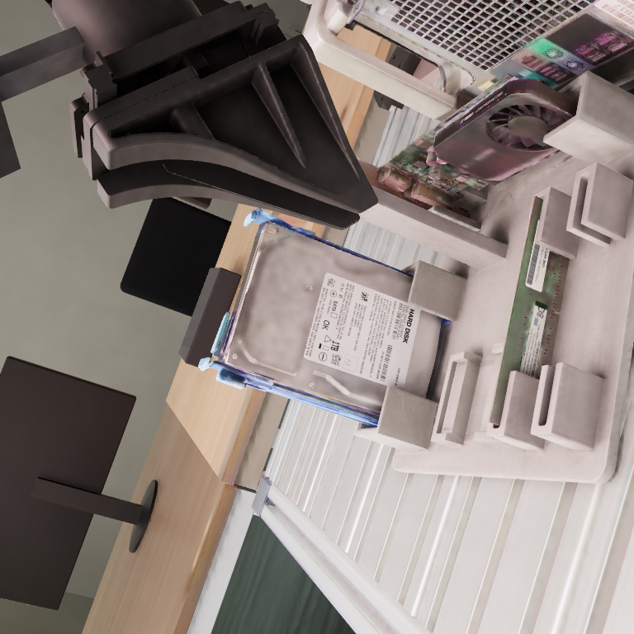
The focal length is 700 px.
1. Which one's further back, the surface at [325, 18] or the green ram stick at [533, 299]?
the surface at [325, 18]
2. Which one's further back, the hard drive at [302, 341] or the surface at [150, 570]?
the surface at [150, 570]
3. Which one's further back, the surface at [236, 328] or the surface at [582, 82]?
the surface at [236, 328]
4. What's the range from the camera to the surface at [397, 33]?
45.9 centimetres
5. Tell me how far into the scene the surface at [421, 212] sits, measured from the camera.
45.0 centimetres
